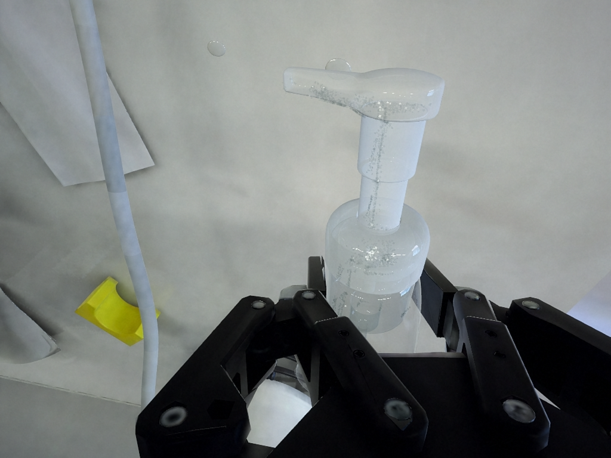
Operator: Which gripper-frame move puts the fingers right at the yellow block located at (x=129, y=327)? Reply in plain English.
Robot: Shift 0.202 metres left, 0.112 metres down and 0.115 metres forward.
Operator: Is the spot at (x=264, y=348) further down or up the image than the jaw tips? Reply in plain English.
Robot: In the image, the spot at (x=264, y=348) appears further down.
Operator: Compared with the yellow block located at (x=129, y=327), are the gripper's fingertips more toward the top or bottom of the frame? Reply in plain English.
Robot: The gripper's fingertips are closer to the top edge than the yellow block located at (x=129, y=327).
